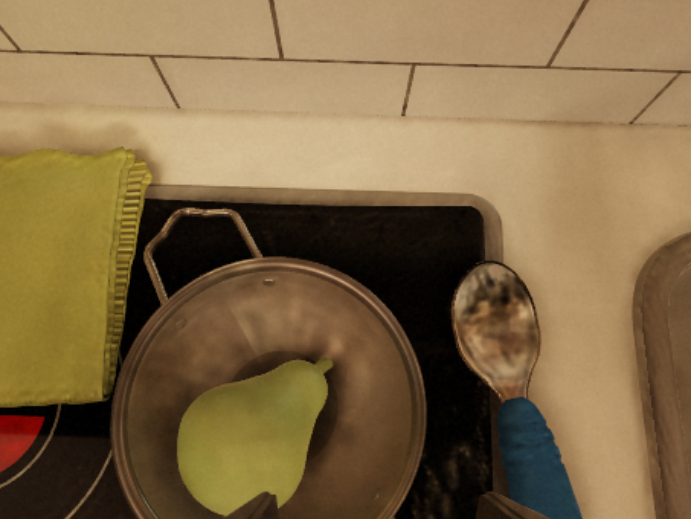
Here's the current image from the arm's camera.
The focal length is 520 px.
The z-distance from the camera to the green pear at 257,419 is fifteen centimetres.
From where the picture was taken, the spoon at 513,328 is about nineteen centimetres away.
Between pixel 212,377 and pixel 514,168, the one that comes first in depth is pixel 212,377.
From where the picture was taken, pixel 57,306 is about nineteen centimetres away.
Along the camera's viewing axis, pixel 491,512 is nine centimetres out.
